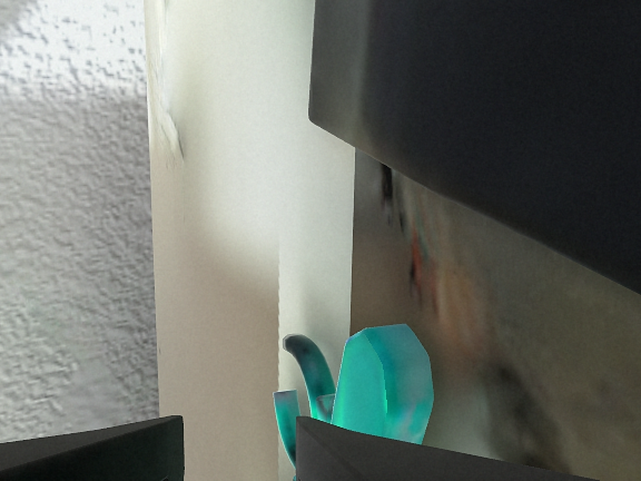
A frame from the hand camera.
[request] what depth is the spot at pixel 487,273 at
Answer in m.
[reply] 0.092 meters.
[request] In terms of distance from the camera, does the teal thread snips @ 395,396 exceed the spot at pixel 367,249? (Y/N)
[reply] N.
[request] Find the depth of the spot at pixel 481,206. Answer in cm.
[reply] 8.8 centimeters.
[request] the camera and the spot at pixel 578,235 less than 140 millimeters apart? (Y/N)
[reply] Y.
